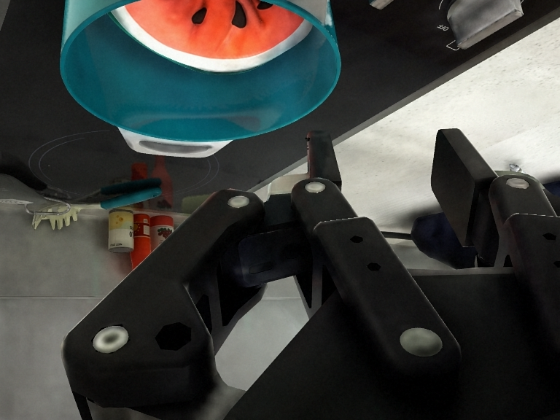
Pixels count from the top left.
(1) distance from camera to the small cylindrical container @ column 116, row 235? I need it in m. Just the number.
Solution: 0.623
(2) I'm trying to tell which is farther from the camera, the spot at pixel column 552, row 273 or the spot at pixel column 242, row 346.
Solution: spot at pixel column 242, row 346
(3) What is the depth value of the spot at pixel column 319, row 375? I need it in m. Just the number.
Solution: 0.080
(4) Guess how far the spot at pixel column 482, row 364 is from the lens. I need it in m. Just the number.
Solution: 0.080
